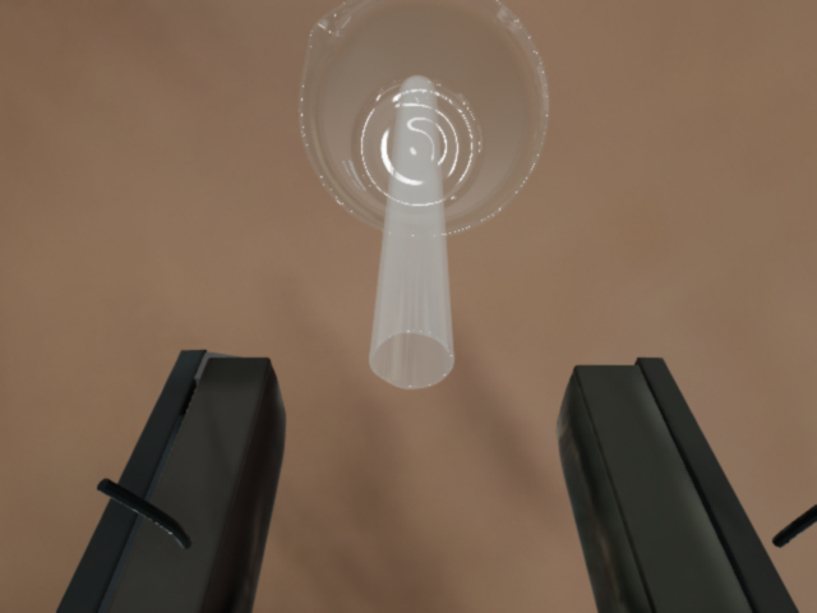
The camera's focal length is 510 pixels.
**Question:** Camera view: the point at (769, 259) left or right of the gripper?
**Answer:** right

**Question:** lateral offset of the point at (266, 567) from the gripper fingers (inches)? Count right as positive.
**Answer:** -3.4

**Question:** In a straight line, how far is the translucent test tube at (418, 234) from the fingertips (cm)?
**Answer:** 4.5

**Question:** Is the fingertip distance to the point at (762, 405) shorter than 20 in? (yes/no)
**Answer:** Yes.

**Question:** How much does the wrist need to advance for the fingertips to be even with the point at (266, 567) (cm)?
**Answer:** 6.5

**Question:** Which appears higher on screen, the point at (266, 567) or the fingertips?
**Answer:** The fingertips.

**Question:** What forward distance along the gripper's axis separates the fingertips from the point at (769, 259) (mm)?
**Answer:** 154

